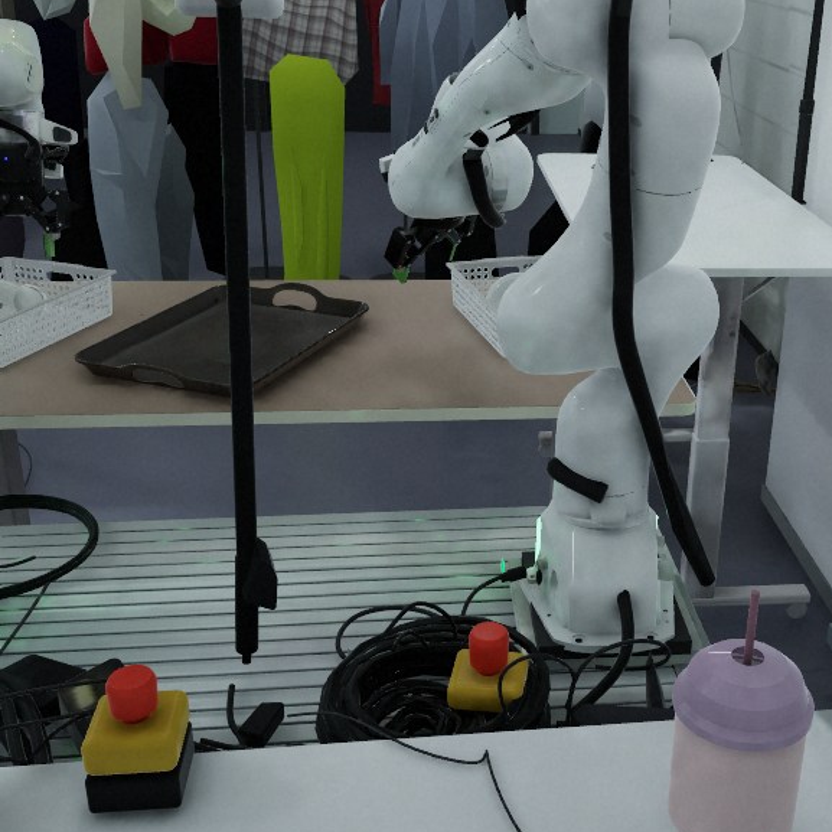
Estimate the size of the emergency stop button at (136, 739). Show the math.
Physical size ~ 11.8 cm
Edges: (132, 664), (141, 810)
Apparent size = sqrt((141 - 132)**2 + (810 - 664)**2) = 146 px
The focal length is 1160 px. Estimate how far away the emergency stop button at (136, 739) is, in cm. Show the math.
Depth = focal length * physical size / apparent size = 1160 * 11.8 / 146 = 93.8 cm
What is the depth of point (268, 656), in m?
1.28
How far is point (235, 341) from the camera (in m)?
1.09
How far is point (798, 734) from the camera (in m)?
0.84
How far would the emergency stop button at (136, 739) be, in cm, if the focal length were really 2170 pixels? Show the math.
Depth = focal length * physical size / apparent size = 2170 * 11.8 / 146 = 175.4 cm
